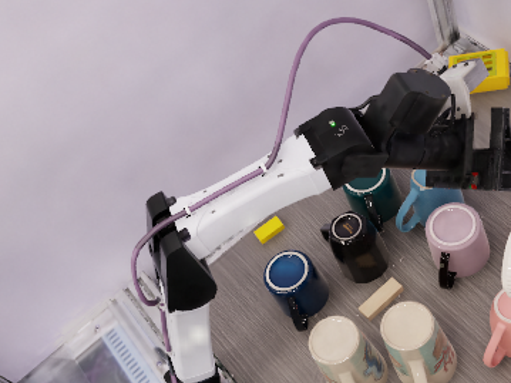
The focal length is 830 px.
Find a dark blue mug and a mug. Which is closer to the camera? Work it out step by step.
Dark blue mug: pixel (288, 289), depth ≈ 130.0 cm
Mug: pixel (409, 345), depth ≈ 113.1 cm
Depths: 113.1 < 130.0
Closer to the camera: mug
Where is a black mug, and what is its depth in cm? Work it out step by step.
Location: (355, 231)
Edge pixels: (335, 258), (379, 235)
Span in pixels = √((379 - 335)² + (258 - 235)²) = 50 px
True span ≈ 7.9 cm
Depth = focal length · true span / span in pixels = 830 · 7.9 / 50 = 131.1 cm
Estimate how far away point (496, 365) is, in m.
1.200
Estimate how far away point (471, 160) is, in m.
1.017
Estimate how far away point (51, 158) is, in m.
1.253
